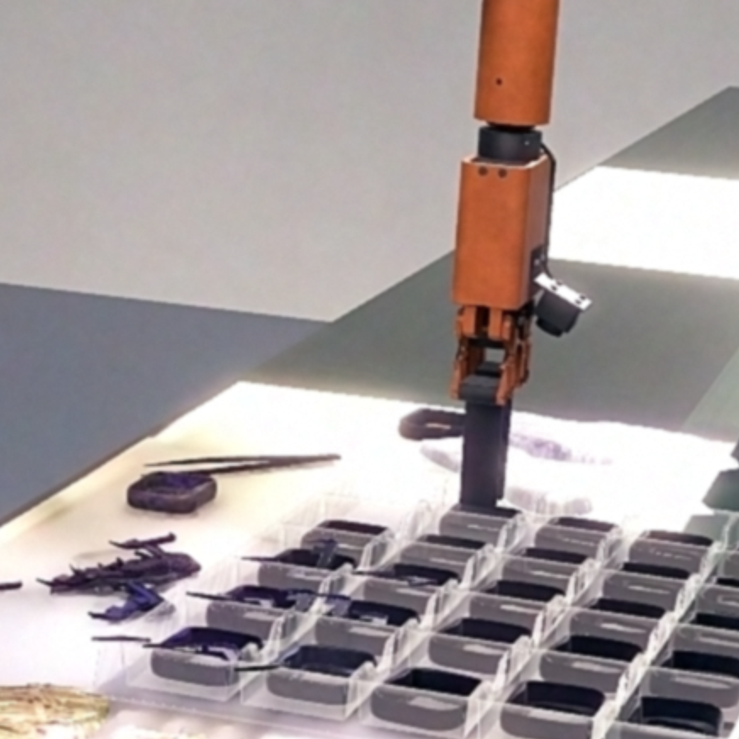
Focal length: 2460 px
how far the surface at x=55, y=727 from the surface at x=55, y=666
My estimate is 0.10 meters.
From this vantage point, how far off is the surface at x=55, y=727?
Somewhere near 1.10 meters.
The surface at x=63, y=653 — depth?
Somewhere near 1.22 meters.
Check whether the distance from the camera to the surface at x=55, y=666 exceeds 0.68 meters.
yes
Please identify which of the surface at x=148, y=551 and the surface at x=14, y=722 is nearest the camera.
The surface at x=14, y=722.
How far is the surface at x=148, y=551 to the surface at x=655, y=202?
Somewhere around 1.63 meters.
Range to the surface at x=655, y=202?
Its depth is about 2.92 meters.
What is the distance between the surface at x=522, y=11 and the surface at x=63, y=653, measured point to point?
Around 0.44 meters.
